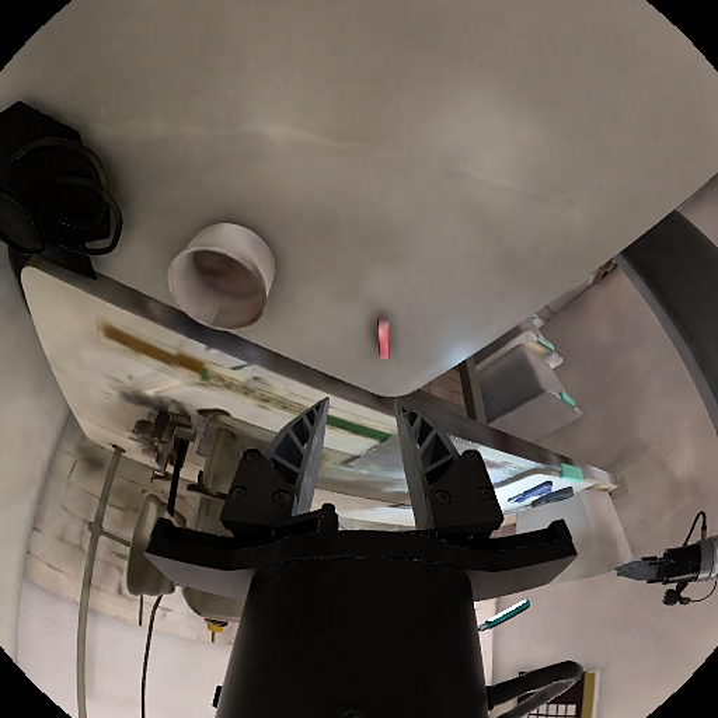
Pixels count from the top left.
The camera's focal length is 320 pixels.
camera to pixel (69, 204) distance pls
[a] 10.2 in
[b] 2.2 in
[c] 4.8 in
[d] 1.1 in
c
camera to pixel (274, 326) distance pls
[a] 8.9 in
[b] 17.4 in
a
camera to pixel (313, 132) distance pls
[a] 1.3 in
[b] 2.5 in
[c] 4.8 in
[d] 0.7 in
c
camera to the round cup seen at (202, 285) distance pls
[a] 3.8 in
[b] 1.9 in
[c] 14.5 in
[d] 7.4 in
d
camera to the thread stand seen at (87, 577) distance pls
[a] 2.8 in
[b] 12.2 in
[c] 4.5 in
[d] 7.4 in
b
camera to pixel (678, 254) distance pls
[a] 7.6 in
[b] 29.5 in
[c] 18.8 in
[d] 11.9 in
a
